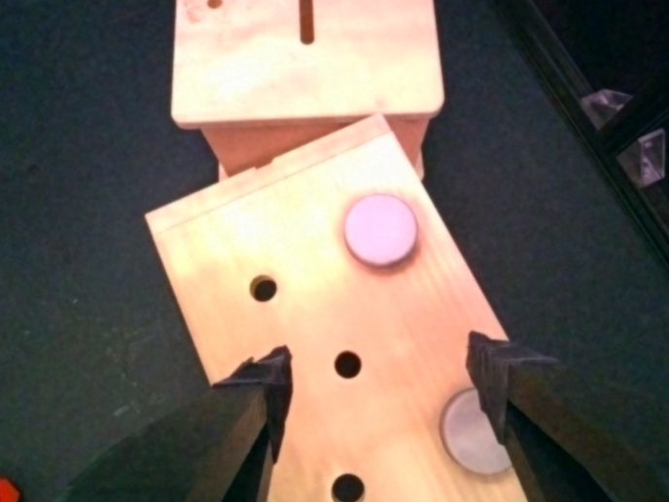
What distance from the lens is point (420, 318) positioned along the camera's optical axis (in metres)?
0.220

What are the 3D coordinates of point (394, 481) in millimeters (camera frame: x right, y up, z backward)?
(25, -94, -203)

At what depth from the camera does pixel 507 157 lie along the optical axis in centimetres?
37.7

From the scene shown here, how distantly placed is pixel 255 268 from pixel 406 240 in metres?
0.070

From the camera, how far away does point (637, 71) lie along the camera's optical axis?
328 mm

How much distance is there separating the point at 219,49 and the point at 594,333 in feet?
1.003

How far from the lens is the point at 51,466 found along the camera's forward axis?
329 millimetres

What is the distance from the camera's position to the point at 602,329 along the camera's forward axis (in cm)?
34.2

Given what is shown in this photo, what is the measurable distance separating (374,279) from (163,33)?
313 millimetres

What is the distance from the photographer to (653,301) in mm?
346

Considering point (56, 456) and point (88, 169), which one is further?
point (88, 169)

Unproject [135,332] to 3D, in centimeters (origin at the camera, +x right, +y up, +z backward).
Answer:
(-13.9, -5.7, -35.0)

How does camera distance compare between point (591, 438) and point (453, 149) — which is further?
point (453, 149)

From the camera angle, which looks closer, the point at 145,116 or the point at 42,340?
the point at 42,340

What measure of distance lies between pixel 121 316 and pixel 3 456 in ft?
0.374

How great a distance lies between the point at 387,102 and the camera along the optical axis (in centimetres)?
26.7

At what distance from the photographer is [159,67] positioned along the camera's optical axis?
0.403 metres
